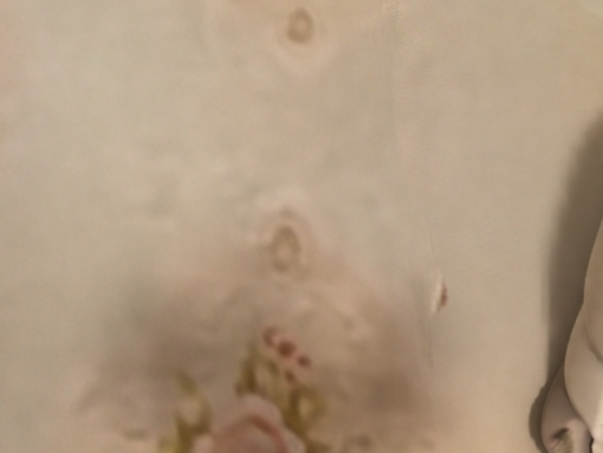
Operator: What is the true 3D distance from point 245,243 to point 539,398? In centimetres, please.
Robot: 17.9 cm.
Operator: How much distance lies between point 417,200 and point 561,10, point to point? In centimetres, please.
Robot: 16.7 cm.
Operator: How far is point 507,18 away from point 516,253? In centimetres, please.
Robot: 16.3 cm.
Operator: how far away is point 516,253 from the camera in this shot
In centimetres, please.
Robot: 42.3 cm.
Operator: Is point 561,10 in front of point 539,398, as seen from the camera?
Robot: Nope.
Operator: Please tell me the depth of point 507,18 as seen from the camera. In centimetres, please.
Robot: 48.2 cm.
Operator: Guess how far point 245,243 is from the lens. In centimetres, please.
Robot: 44.1 cm.
